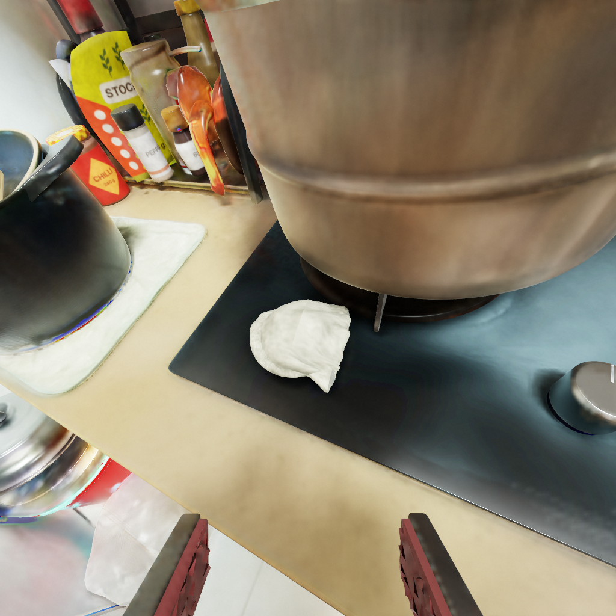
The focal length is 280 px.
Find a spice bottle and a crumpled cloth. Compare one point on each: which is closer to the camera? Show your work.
Spice bottle: at (157, 165), depth ≈ 47.4 cm
Crumpled cloth: at (306, 329), depth ≈ 22.2 cm
Compare the depths: 22.2 < 47.4
Closer: crumpled cloth
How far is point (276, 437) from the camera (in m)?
0.223
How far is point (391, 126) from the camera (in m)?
0.104
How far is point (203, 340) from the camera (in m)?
0.284
